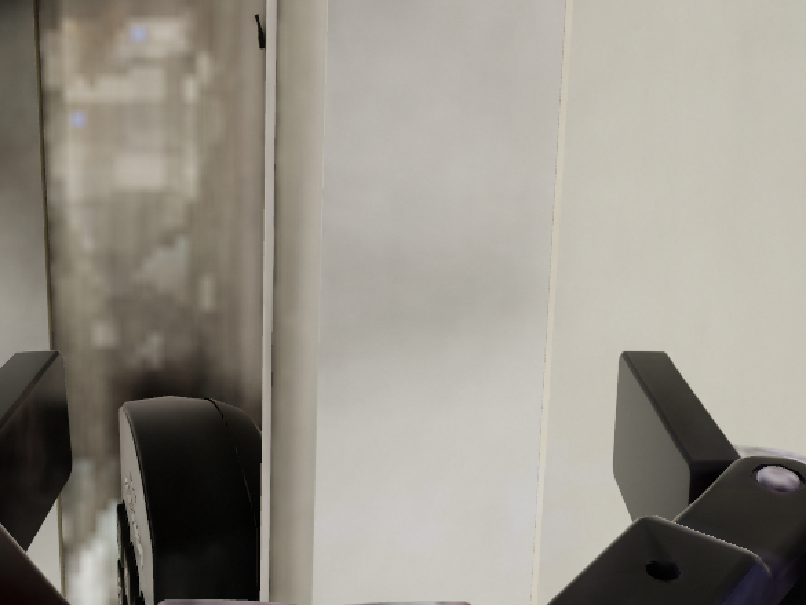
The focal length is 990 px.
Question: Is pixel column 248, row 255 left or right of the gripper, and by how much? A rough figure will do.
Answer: Taken left-right from the claw, pixel column 248, row 255 is located 2 cm to the left.

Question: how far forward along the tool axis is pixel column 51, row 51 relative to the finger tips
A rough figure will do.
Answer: Measured along the approach axis, the fingertips are short of pixel column 51, row 51 by 1 cm.

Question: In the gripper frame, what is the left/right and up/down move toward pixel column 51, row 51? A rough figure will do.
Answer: The alignment correction needed for pixel column 51, row 51 in gripper coordinates is 5 cm to the left and 5 cm up.

